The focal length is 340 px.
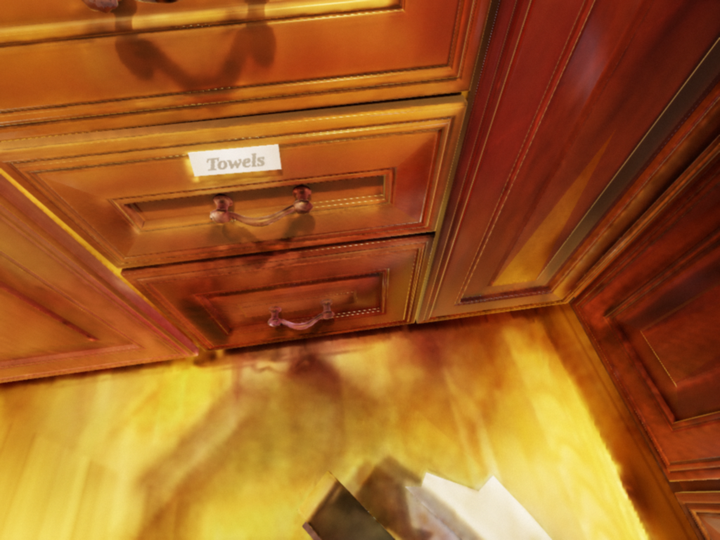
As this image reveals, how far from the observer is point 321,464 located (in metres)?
0.597

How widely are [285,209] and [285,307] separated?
0.723 feet

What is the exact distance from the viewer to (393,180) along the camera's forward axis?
324 mm

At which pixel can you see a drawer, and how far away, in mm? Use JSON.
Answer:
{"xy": [355, 163], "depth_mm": 300}

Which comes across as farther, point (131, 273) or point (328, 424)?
point (328, 424)

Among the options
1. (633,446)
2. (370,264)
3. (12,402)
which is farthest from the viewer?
(12,402)

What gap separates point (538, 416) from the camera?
630 millimetres

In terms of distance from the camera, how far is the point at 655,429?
1.550 feet

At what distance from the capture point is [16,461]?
613 mm

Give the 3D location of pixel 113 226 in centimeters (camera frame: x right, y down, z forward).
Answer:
(-23.6, -4.2, 32.5)

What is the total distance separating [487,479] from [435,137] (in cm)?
57.3

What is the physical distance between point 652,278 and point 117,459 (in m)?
0.901

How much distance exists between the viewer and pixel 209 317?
1.607 feet

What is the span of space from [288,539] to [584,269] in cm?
62.8

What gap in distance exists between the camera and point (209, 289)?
432mm

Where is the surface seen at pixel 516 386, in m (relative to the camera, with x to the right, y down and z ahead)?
(0.305, 0.227, 0.661)

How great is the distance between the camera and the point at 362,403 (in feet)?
2.139

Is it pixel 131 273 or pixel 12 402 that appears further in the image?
pixel 12 402
